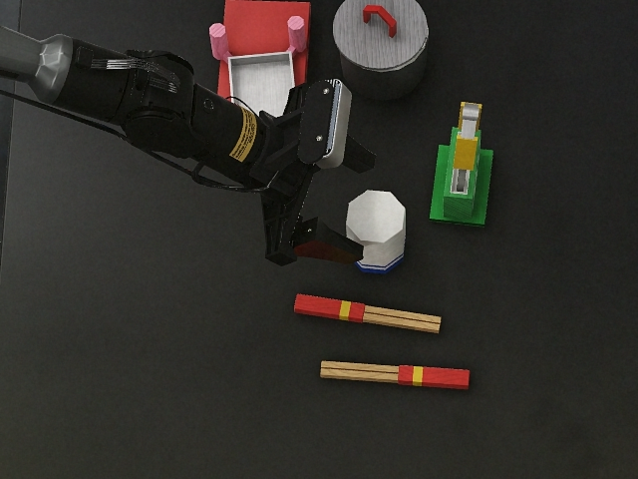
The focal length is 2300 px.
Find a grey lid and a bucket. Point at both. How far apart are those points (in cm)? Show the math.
Grey lid: pixel (391, 33), depth ≈ 208.5 cm
Bucket: pixel (381, 86), depth ≈ 211.3 cm
Offset in the image plane ≈ 4.7 cm
Depth offset = 211.3 - 208.5 = 2.8 cm
Total distance = sqrt(offset in the image plane^2 + depth offset^2) = sqrt(4.7^2 + 2.8^2) = 5.5 cm
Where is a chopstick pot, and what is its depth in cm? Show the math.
Pixel: (383, 234)
Edge pixels: (346, 231), (405, 231)
Size in pixels = 405 - 346 = 59 px
True size ≈ 5.2 cm
Depth = focal length * true size / size in pixels = 2300 * 5.2 / 59 = 202.7 cm
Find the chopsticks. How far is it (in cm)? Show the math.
Pixel: (438, 378)
Edge pixels: (321, 369), (469, 379)
Size in pixels = sqrt((469 - 321)^2 + (379 - 369)^2) = 148 px
True size ≈ 13.0 cm
Depth = focal length * true size / size in pixels = 2300 * 13.0 / 148 = 202.0 cm
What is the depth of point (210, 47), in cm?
217.2
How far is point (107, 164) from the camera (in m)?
2.122
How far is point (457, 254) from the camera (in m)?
2.069
